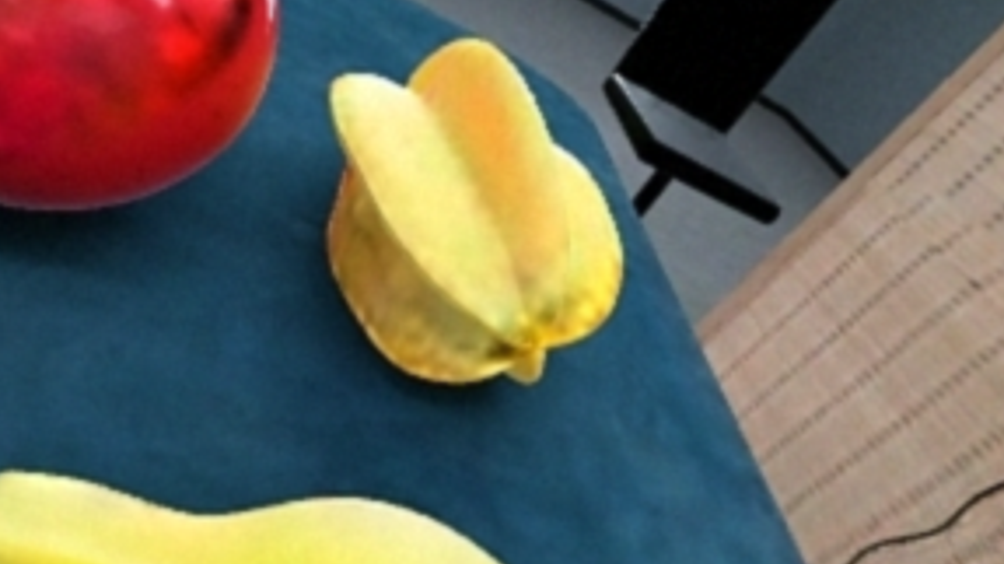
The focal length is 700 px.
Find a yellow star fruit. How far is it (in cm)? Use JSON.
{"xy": [488, 260], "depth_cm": 14.1}
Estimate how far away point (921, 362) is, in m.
0.730
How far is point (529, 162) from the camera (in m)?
0.143
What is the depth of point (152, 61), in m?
0.113
